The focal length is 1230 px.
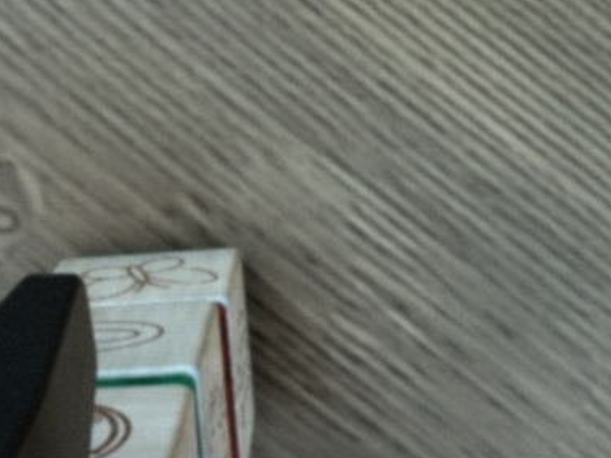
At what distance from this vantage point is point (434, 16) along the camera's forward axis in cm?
19.6

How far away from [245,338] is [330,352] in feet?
0.058

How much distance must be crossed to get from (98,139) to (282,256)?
36mm

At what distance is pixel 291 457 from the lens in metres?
0.214

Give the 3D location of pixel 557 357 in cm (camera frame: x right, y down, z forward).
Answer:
(4.3, 2.2, 20.9)

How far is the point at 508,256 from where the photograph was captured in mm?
205

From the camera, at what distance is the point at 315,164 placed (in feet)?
0.661

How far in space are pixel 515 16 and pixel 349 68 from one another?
2.8 cm

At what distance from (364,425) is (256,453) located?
0.063 feet

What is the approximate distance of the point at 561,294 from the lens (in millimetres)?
206

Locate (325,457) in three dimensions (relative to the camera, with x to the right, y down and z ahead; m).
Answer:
(0.003, 0.039, 0.214)

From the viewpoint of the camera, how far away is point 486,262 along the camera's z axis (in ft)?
0.673

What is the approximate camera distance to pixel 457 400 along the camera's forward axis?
211 mm

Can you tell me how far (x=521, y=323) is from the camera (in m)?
0.208

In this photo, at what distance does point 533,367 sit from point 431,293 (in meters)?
0.022

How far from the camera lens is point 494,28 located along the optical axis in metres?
0.196

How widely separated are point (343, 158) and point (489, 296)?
0.112 ft

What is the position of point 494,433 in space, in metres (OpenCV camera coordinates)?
(0.033, 0.035, 0.212)
